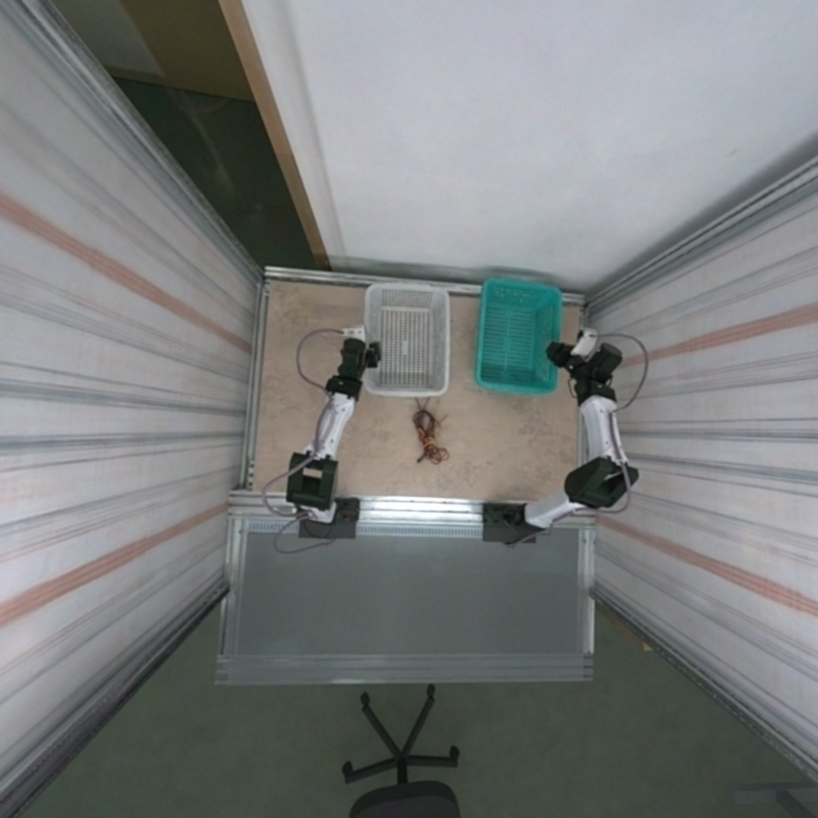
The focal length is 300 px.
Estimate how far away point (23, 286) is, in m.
0.40
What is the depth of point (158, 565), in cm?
67.8
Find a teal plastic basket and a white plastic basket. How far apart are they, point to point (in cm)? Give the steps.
Teal plastic basket: at (551, 384), depth ≈ 95.9 cm
White plastic basket: at (373, 387), depth ≈ 95.0 cm
Gap across the image ≈ 56.7 cm
Depth gap = 95.9 - 95.0 = 0.9 cm
Straight-line distance = √(gap across the image² + depth gap²) = √(56.7² + 0.9²) = 56.7 cm
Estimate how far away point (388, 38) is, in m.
0.45
